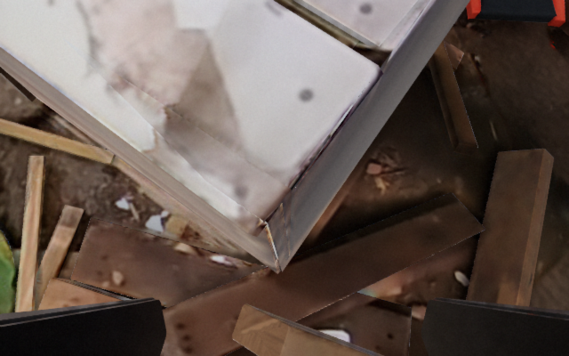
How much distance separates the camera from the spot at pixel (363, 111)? ~18.6 cm
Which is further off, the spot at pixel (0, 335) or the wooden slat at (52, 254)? the wooden slat at (52, 254)
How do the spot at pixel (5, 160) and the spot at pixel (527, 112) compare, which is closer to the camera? the spot at pixel (5, 160)
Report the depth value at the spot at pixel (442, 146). ~53.4 cm
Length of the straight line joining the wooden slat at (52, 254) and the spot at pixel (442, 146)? ~49.7 cm
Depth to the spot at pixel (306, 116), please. ~14.9 cm
